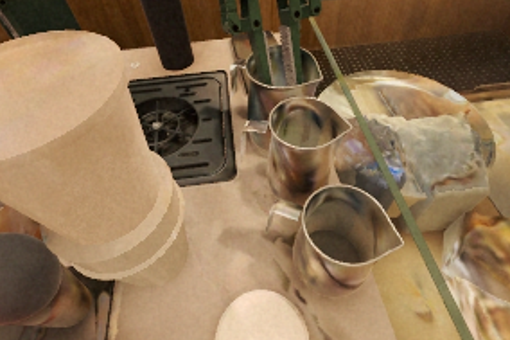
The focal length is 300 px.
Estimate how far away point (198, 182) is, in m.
0.33
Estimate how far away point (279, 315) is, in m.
0.23
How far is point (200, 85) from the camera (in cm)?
44.0
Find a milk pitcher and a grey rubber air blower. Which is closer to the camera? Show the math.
Milk pitcher: at (329, 220), depth ≈ 27.5 cm
Grey rubber air blower: at (8, 259), depth ≈ 16.3 cm
Depths: 16.3 < 27.5
Closer to the camera: grey rubber air blower
